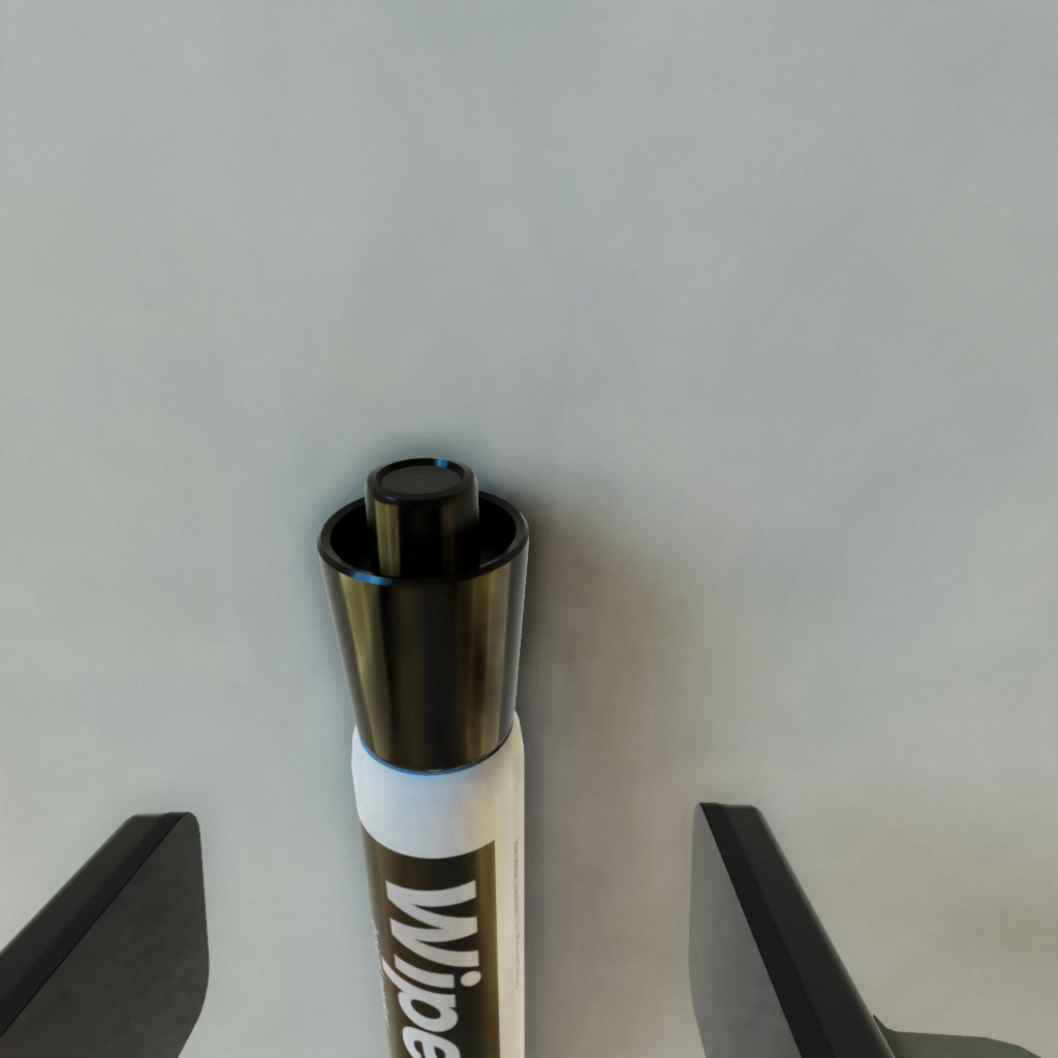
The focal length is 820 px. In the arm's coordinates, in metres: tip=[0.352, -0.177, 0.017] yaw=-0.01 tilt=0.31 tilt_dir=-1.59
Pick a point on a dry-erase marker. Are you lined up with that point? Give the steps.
Dry-erase marker: pixel (432, 998)
Going straight down, the gripper lands at: (461, 762)
Gap right in the image ≈ -0.003 m
Gap up in the image ≈ -0.018 m
Image right, in the arm's axes = (cos(yaw), sin(yaw)) = (cos(-0.01), sin(-0.01)) = (1.000, -0.010)
Image up, in the arm's axes = (-sin(yaw), cos(yaw)) = (0.010, 1.000)
Move = gap right · image right + gap up · image up = -0.003 · (1.000, -0.010) + (-0.018) · (0.010, 1.000) = (-0.003, -0.018) m
New position = tip + move = (0.352, -0.177) + (-0.003, -0.018) = (0.349, -0.195) m
Length of the move = √((-0.003)² + (-0.018)²) = 0.018 m
Lined up (within 0.02 m)? 0.018 < 0.02, so yes
